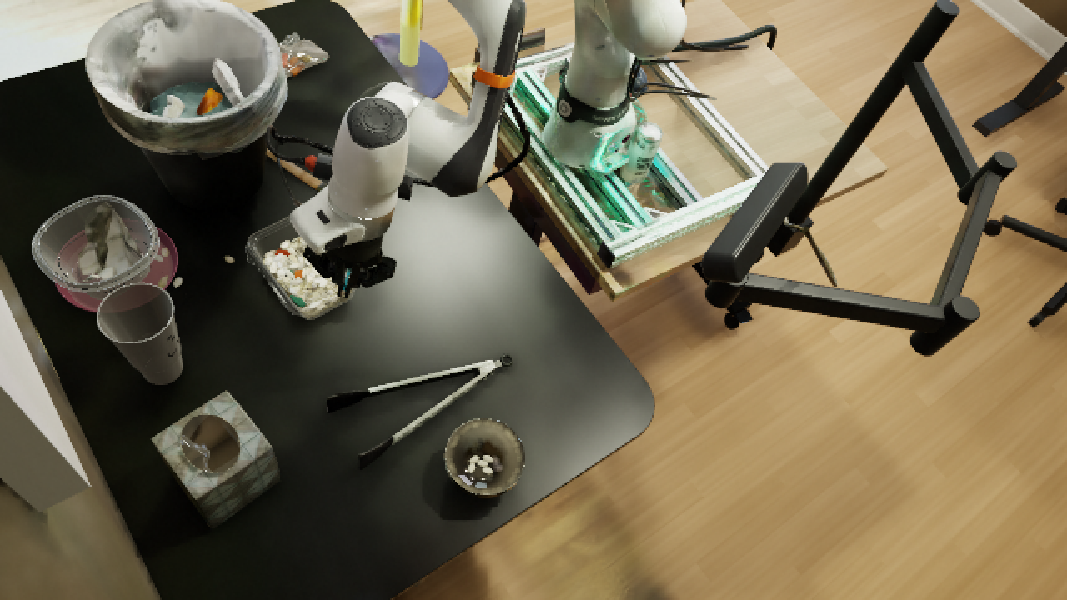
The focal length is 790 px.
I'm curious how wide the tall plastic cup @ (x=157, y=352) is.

~0.3 ft

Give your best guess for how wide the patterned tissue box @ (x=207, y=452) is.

~0.4 ft

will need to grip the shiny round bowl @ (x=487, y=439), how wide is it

~0.4 ft

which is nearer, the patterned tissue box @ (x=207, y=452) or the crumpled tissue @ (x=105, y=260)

The patterned tissue box

